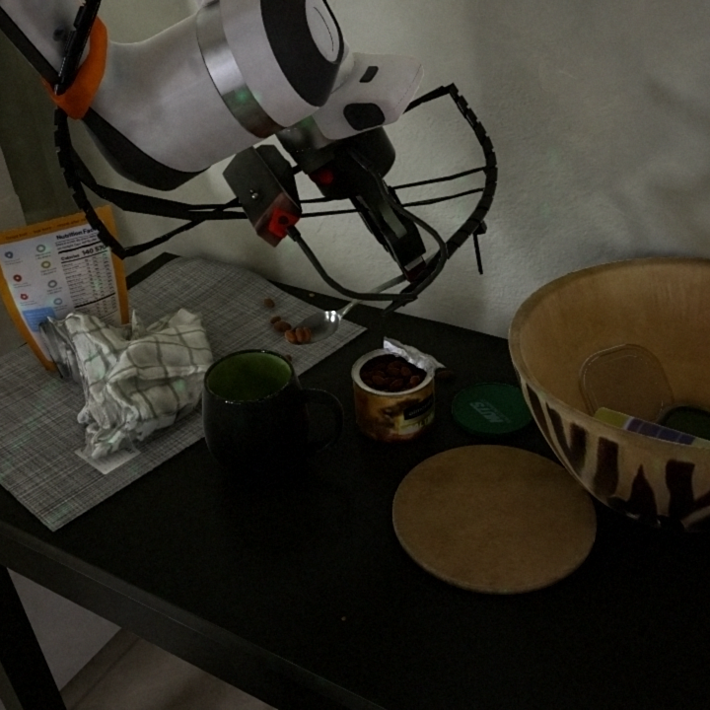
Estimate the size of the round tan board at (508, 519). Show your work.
Actual size: about 18.2 cm
Edges: (392, 519), (596, 519)
Size in the image = 596 - 392 = 204 px
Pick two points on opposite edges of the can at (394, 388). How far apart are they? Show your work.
Actual size: about 10.7 cm
Edges: (383, 442), (404, 345)
Size in the image = sqrt((404 - 383)^2 + (442 - 345)^2) = 99 px
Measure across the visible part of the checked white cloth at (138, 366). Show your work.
Actual size: about 14.7 cm
Edges: (82, 384), (209, 346)
Size in the image = sqrt((209 - 82)^2 + (384 - 346)^2) = 133 px
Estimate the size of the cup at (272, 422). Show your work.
Actual size: about 12.6 cm
Edges: (234, 352), (295, 465)
Size in the image = sqrt((295 - 234)^2 + (465 - 352)^2) = 128 px
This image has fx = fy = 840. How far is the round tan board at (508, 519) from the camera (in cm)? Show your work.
Distance = focal length * actual size / size in the image = 840 * 18.2 / 204 = 74.9 cm
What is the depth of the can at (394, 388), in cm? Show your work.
Distance = focal length * actual size / size in the image = 840 * 10.7 / 99 = 90.8 cm
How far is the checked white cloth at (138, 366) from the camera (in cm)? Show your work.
Distance = focal length * actual size / size in the image = 840 * 14.7 / 133 = 92.8 cm
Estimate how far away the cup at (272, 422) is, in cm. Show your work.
Distance = focal length * actual size / size in the image = 840 * 12.6 / 128 = 82.7 cm
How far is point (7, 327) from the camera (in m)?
1.20
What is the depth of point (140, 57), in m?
0.57
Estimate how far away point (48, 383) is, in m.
1.00
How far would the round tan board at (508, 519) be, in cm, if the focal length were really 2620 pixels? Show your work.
Distance = focal length * actual size / size in the image = 2620 * 18.2 / 204 = 233.7 cm
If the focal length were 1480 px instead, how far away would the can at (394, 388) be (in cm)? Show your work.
Distance = focal length * actual size / size in the image = 1480 * 10.7 / 99 = 160.0 cm
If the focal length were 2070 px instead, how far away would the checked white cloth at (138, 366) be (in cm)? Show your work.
Distance = focal length * actual size / size in the image = 2070 * 14.7 / 133 = 228.8 cm
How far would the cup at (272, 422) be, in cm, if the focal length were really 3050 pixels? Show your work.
Distance = focal length * actual size / size in the image = 3050 * 12.6 / 128 = 300.2 cm
